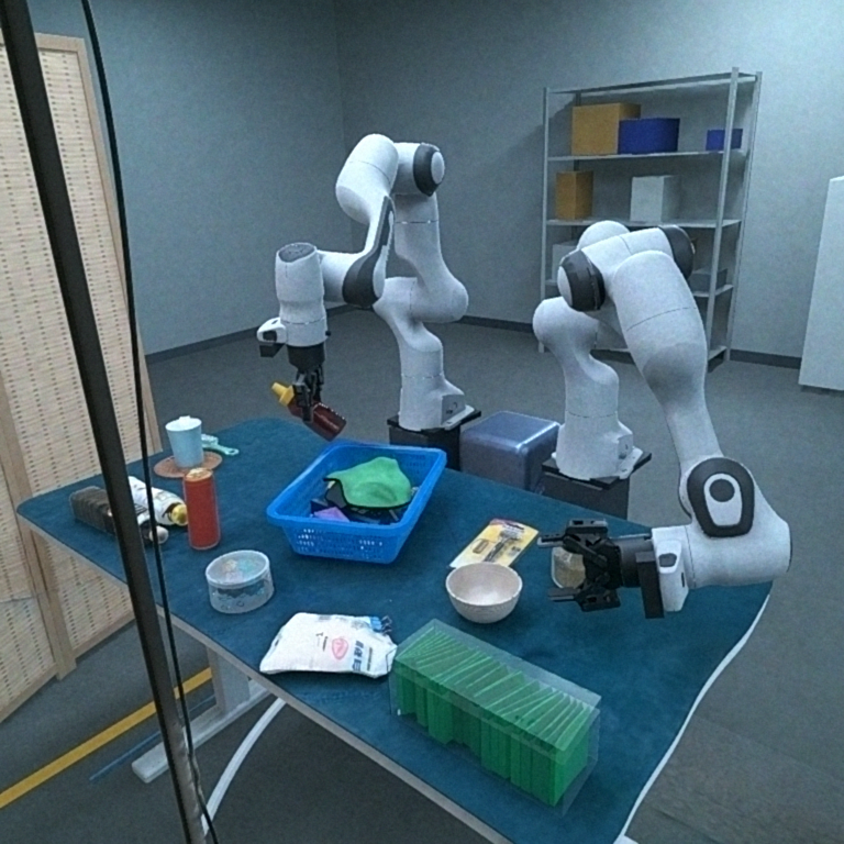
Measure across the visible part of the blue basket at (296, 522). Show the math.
True size ≈ 27.4 cm
Edge pixels: (283, 492), (423, 507)
Size in pixels = √((423 − 283)² + (507 − 492)²) = 141 px
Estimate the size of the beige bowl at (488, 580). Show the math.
True size ≈ 11.2 cm
Edge pixels: (448, 592), (519, 592)
Size in pixels = 519 − 448 = 71 px
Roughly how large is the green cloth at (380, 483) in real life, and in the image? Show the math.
True size ≈ 15.4 cm
Edge pixels: (333, 483), (409, 483)
Size in pixels = 409 − 333 = 76 px
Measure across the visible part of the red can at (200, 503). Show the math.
True size ≈ 15.3 cm
Edge pixels: (197, 469), (205, 549)
Size in pixels = √((205 − 197)² + (549 − 469)²) = 80 px
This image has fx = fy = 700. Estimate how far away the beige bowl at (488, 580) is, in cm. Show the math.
Depth = focal length × true size / size in pixels = 700 × 11.2 / 71 = 110.4 cm
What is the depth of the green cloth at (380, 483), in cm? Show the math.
Depth = focal length × true size / size in pixels = 700 × 15.4 / 76 = 141.8 cm
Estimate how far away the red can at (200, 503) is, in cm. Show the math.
Depth = focal length × true size / size in pixels = 700 × 15.3 / 80 = 133.9 cm
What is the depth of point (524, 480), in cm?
170.4
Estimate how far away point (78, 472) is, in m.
2.065
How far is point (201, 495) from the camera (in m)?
1.301
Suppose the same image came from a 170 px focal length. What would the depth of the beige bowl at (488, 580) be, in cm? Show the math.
Depth = focal length × true size / size in pixels = 170 × 11.2 / 71 = 26.8 cm
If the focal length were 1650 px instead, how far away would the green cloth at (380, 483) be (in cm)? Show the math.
Depth = focal length × true size / size in pixels = 1650 × 15.4 / 76 = 334.3 cm
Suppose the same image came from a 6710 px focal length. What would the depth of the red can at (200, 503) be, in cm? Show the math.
Depth = focal length × true size / size in pixels = 6710 × 15.3 / 80 = 1283.3 cm
